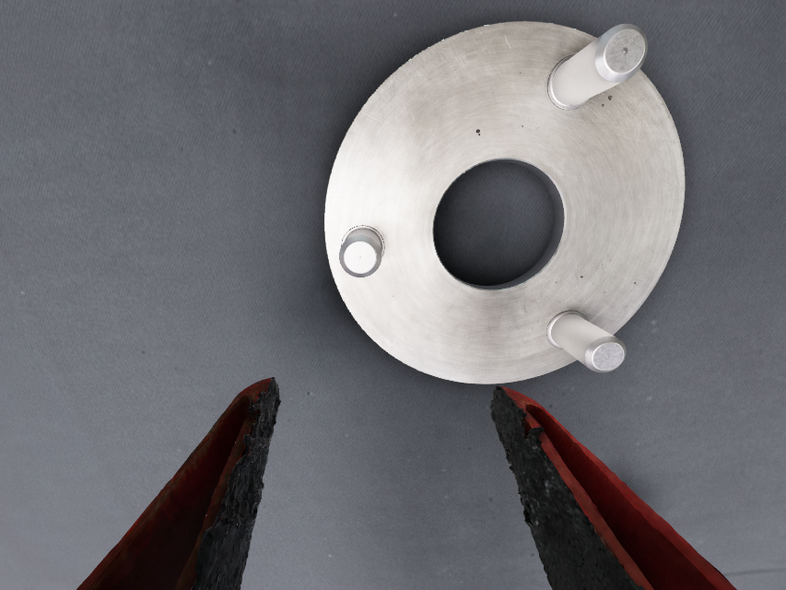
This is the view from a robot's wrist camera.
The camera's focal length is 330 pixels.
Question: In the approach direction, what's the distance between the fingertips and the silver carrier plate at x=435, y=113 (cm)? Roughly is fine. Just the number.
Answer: 6

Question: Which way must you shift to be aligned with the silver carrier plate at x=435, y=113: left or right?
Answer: right

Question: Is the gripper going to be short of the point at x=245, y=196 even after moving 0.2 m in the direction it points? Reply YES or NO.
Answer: NO.

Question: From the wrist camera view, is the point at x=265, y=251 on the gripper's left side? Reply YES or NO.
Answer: YES.

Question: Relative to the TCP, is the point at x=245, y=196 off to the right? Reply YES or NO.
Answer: NO.

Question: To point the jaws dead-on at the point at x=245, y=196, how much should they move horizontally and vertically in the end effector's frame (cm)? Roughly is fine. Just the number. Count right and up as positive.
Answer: [-6, 5]

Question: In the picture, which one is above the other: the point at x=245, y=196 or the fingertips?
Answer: The point at x=245, y=196.

